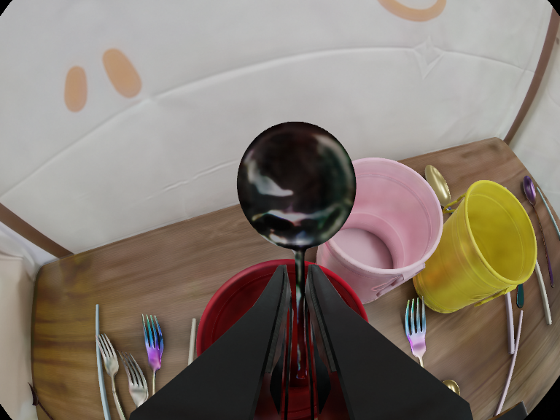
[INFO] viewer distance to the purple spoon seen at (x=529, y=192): 253 mm
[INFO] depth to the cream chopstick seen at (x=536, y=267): 186 mm
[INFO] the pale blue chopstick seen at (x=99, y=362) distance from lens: 176 mm
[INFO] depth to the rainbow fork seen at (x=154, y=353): 190 mm
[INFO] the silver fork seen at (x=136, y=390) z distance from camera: 165 mm
